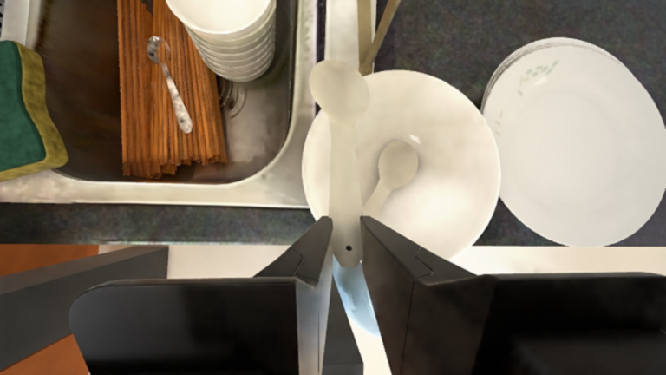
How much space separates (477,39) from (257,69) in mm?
290

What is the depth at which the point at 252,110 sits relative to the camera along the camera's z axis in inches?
17.29

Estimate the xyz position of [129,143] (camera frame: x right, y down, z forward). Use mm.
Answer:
(-269, -58, 353)

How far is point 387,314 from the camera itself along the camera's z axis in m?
0.075

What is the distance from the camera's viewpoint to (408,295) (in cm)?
6.0

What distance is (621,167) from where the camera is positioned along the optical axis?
273 millimetres

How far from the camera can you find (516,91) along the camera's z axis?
26.4 centimetres

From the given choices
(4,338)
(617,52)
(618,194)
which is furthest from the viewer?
(4,338)

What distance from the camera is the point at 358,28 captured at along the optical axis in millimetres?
237

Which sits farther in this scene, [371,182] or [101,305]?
[371,182]

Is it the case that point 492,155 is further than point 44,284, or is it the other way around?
point 44,284

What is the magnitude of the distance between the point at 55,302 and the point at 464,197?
85.2 centimetres

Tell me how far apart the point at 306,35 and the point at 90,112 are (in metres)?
0.306

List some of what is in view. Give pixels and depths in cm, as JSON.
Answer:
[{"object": "white bowl", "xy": [260, 48], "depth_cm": 34.0}, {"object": "white spoon", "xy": [342, 83], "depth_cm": 16.6}, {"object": "white plate", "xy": [591, 135], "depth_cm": 27.6}]

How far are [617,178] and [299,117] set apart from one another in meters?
0.335

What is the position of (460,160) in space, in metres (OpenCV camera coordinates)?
(0.114, -0.024, 0.239)

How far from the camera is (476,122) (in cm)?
21.7

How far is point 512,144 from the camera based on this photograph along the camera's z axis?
265 millimetres
